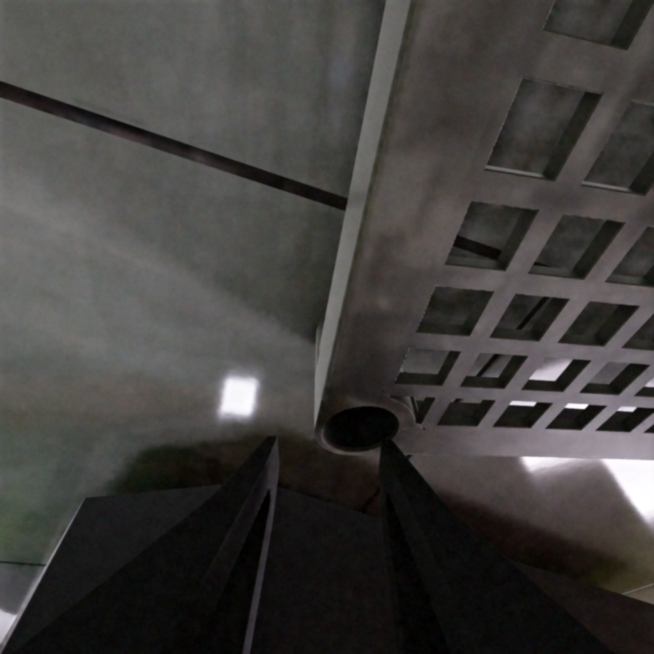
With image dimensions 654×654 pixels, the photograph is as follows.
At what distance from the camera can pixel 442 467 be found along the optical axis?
21.9cm

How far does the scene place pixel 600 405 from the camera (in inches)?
4.41

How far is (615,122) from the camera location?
57 millimetres

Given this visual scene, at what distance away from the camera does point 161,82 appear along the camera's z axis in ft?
0.299

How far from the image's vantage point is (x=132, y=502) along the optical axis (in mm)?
157

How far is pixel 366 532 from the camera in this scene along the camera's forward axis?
0.171 m

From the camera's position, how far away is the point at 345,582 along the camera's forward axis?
0.148 metres

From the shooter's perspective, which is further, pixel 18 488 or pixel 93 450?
pixel 18 488

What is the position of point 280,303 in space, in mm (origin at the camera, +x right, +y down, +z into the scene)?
(-19, -9, 137)

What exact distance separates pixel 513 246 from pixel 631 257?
9.5 centimetres

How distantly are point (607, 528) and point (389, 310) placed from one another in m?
0.351

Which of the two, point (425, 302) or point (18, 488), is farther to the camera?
point (18, 488)

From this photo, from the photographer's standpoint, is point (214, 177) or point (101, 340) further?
point (101, 340)

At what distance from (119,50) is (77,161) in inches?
1.36

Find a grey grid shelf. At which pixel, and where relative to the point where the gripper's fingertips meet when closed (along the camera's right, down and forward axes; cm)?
[384, 246], offset (1.1, -5.6, -3.9)

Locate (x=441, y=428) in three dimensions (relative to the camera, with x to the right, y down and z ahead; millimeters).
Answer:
(38, 33, 111)

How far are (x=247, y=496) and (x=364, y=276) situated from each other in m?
0.053

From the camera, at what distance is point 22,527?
10.36 inches
